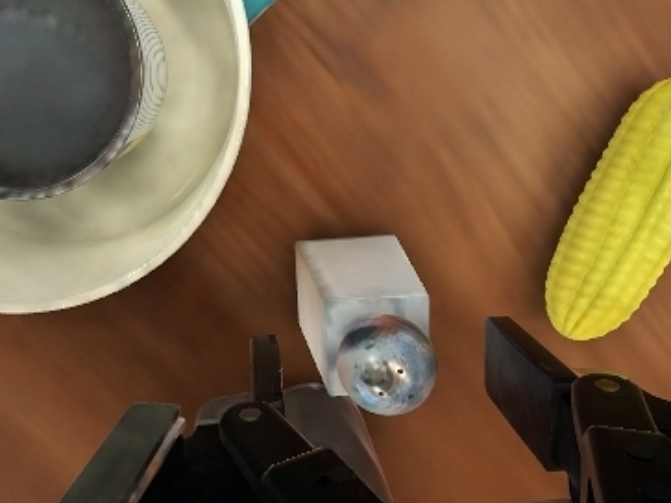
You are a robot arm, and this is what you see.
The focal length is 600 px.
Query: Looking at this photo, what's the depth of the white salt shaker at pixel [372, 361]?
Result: The white salt shaker at pixel [372, 361] sits 150 mm from the camera.
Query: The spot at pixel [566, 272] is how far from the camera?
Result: Seen from the camera, the spot at pixel [566, 272] lies at a depth of 213 mm.
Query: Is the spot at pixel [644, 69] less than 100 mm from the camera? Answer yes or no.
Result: no
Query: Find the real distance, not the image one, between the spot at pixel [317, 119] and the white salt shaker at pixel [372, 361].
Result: The direct distance between the spot at pixel [317, 119] and the white salt shaker at pixel [372, 361] works out to 95 mm.
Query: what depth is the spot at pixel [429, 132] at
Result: From the lens, the spot at pixel [429, 132] is about 216 mm away.
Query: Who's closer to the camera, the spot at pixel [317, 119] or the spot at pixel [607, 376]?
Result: Of the spot at pixel [317, 119] and the spot at pixel [607, 376], the lower depth value goes to the spot at pixel [607, 376].
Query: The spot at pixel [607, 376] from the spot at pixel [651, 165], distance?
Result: The spot at pixel [607, 376] and the spot at pixel [651, 165] are 97 mm apart.
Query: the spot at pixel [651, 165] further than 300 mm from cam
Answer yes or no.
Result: no
